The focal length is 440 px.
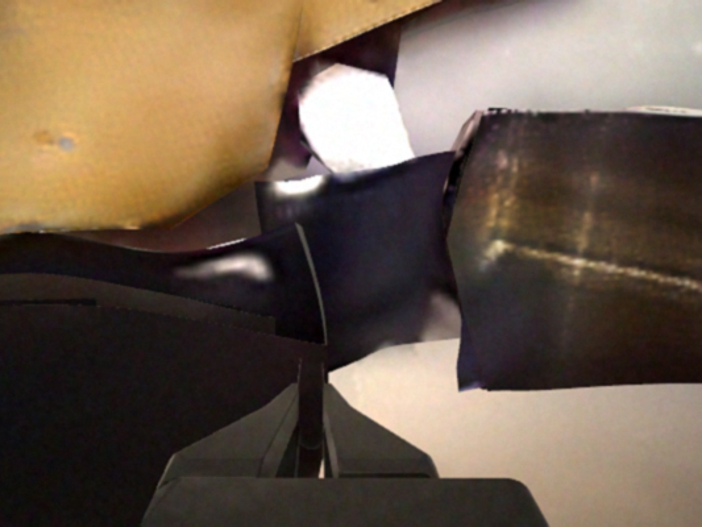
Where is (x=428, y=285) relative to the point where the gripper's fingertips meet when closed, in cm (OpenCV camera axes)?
(4.8, -4.0, 3.1)

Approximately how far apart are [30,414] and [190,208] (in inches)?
3.92

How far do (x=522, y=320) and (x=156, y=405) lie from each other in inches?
5.84

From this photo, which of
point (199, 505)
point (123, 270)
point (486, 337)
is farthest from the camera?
point (486, 337)

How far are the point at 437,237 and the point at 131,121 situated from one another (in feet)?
0.416

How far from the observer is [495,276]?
18.5 centimetres

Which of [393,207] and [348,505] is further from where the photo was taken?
[393,207]

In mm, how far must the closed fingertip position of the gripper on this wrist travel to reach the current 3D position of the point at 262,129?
103

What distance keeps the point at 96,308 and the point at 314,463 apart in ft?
0.321

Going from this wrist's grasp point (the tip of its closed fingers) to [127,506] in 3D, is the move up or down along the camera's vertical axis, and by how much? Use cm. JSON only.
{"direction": "down", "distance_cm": 4.8}

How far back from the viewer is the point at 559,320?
0.186 metres

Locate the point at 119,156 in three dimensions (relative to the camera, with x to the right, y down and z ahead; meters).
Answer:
(-0.082, -0.038, 0.151)

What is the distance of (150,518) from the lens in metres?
0.073

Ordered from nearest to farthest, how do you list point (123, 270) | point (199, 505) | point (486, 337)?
point (199, 505)
point (123, 270)
point (486, 337)

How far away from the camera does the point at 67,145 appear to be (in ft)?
0.471

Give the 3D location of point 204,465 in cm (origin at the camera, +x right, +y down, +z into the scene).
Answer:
(-2.8, 3.9, 8.3)

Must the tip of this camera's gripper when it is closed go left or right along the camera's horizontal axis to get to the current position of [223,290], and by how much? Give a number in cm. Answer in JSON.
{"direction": "left", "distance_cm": 3.2}

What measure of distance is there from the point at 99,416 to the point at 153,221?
0.077 metres

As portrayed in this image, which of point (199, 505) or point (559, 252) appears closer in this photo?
point (199, 505)

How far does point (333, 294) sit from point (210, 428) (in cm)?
7.2

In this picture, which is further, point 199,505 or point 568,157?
point 568,157

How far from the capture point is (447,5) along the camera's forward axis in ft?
0.621

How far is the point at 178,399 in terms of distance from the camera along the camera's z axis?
16.1 centimetres

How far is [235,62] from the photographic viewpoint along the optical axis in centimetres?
14.6

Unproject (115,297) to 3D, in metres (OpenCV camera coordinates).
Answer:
(-0.085, 0.012, 0.154)

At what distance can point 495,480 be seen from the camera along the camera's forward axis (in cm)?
8.3

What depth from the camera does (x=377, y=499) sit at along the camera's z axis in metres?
0.079
